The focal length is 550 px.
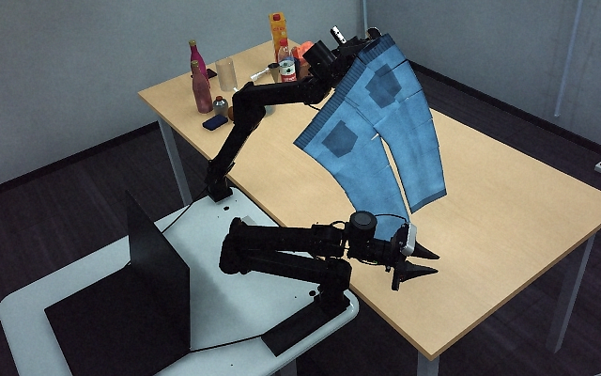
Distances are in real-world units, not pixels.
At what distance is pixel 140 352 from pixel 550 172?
133.1cm

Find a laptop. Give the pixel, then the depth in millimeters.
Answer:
(136, 302), 1482 millimeters

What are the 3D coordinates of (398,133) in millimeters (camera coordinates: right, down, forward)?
(237, -130, 1331)

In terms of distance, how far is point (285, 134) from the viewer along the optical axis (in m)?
2.086

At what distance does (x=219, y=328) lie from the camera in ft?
4.627

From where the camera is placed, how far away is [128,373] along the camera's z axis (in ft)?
4.295

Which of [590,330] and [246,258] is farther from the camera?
[590,330]

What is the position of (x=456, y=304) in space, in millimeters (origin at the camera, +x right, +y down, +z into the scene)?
(394, 292, 1388)

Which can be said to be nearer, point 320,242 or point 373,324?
point 320,242

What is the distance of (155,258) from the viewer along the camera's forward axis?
1.393 m

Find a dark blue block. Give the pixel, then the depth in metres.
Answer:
(218, 122), 2.170 metres

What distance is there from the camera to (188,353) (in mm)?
1360

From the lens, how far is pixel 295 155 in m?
1.973

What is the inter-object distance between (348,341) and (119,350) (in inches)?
41.50

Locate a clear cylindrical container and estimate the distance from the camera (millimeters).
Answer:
(226, 83), 2371 millimeters

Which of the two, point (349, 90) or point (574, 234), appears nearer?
point (349, 90)

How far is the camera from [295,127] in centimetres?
212.1

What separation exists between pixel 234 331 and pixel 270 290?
0.503 ft

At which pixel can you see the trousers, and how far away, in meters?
(369, 180), 1.371 meters

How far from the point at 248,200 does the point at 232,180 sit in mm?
147

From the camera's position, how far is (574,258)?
1.753m
